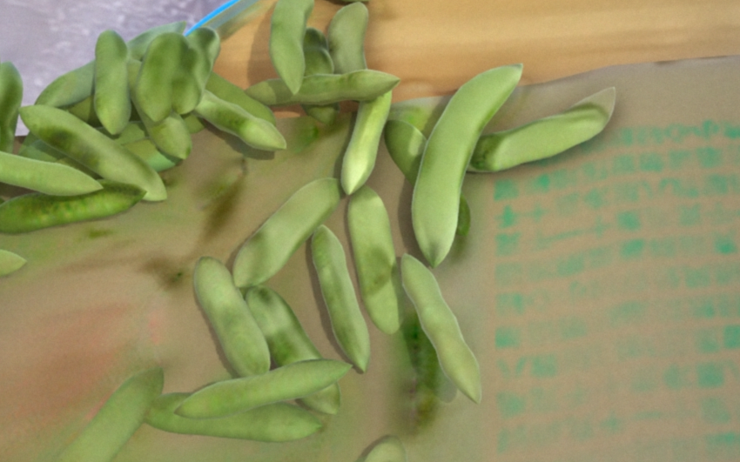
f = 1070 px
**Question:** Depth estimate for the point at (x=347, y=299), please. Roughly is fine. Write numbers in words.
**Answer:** twelve inches

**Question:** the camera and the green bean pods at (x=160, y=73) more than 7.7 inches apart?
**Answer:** yep

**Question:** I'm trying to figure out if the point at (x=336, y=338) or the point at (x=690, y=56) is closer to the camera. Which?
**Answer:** the point at (x=336, y=338)

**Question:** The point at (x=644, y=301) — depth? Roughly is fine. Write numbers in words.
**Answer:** twelve inches

